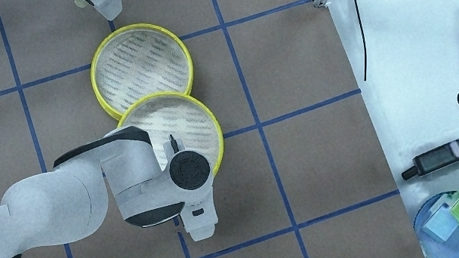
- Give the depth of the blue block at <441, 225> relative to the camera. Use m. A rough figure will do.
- Maybe 1.9 m.
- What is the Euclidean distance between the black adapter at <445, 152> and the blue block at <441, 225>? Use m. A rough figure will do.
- Estimated: 0.2 m.
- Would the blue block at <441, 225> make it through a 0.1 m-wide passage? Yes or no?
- Yes
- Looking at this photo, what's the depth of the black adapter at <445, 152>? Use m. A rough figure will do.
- Close to 2.0 m.
